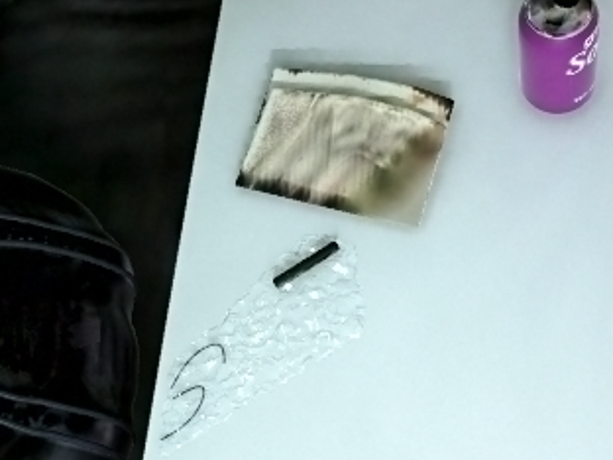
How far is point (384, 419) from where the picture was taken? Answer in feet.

Around 4.1 ft.

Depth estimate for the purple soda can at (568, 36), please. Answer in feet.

That's 4.1 ft.

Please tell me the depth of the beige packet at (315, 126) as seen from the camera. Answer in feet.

The camera is 4.5 ft from the beige packet at (315, 126).

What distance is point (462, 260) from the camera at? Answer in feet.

Estimated at 4.3 ft.

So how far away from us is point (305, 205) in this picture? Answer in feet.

4.4 ft or so.

